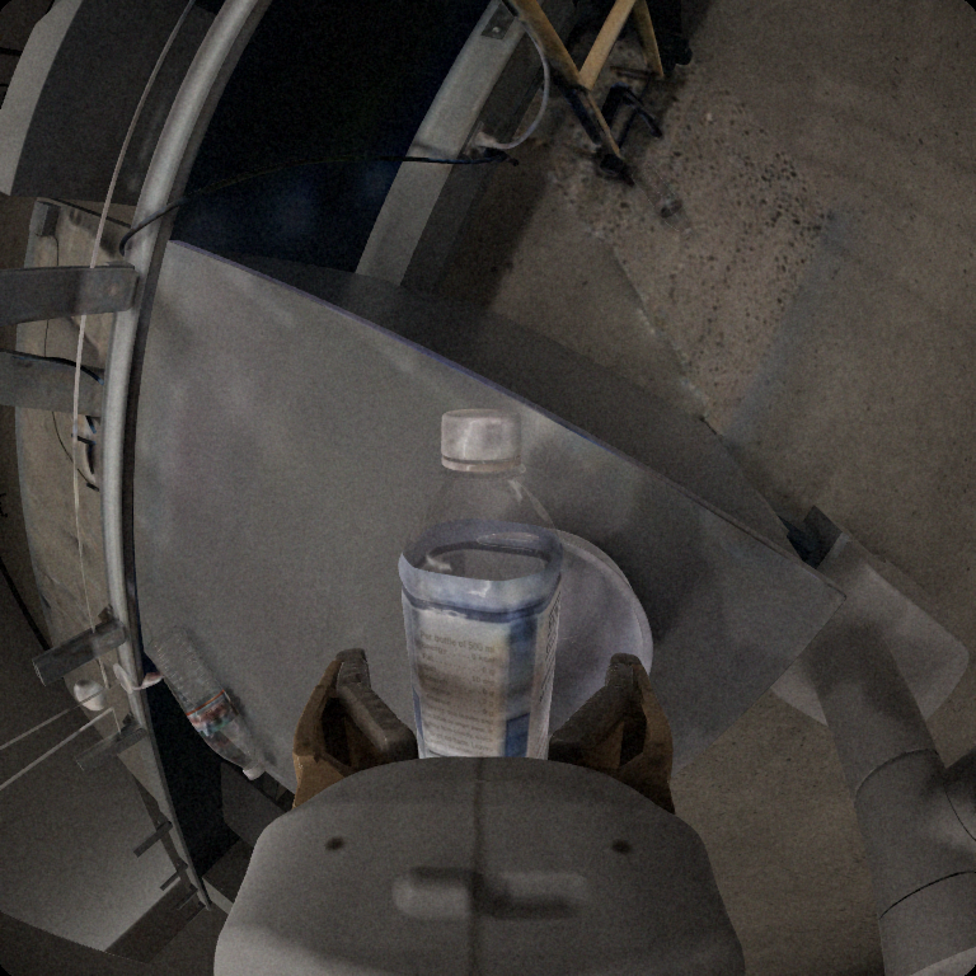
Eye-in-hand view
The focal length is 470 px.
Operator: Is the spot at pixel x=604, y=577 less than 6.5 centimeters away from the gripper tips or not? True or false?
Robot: False
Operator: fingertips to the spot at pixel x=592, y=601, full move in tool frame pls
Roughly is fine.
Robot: Travel 6 centimeters to the right, 1 centimeter up and 8 centimeters forward.
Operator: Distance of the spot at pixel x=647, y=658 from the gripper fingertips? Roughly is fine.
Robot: About 8 centimeters from the spot at pixel x=647, y=658.
